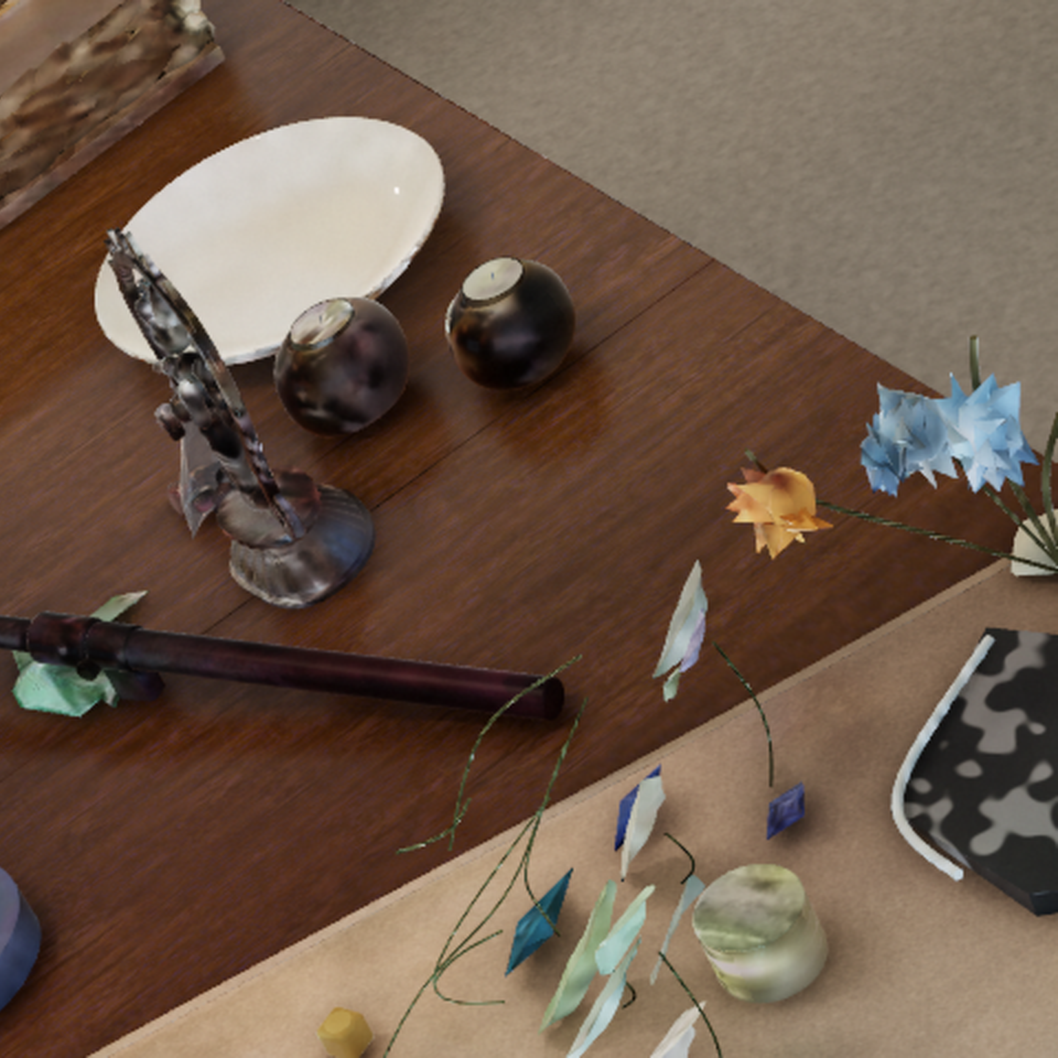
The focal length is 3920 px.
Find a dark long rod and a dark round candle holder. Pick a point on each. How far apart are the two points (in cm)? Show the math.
Dark long rod: pixel (124, 660), depth ≈ 202.3 cm
Dark round candle holder: pixel (331, 318), depth ≈ 213.4 cm
Difference in the image plane ≈ 21.3 cm
Depth difference = 213.4 - 202.3 = 11.1 cm
Total distance = sqrt(difference in the image plane^2 + depth difference^2) = sqrt(21.3^2 + 11.1^2) = 24.0 cm
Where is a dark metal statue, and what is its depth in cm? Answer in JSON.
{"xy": [329, 527], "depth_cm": 205.9}
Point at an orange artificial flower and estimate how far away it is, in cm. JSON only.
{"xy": [765, 501], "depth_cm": 172.9}
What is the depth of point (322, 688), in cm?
196.5
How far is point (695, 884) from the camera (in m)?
1.65
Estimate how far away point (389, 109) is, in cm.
237.9
